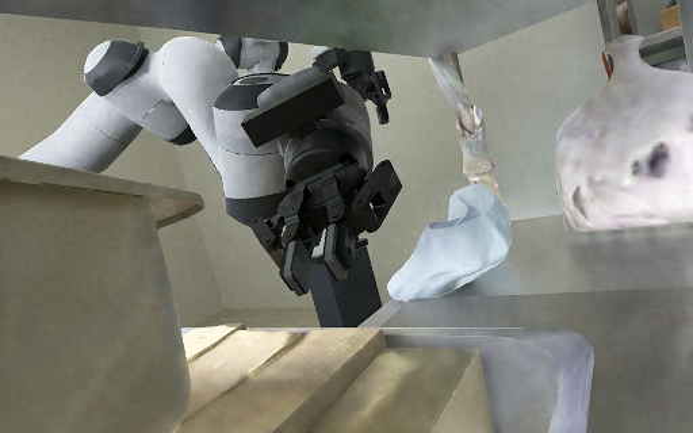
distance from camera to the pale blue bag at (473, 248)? 25.3 inches
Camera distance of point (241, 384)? 11.7 inches
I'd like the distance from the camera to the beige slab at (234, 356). 13.5 inches
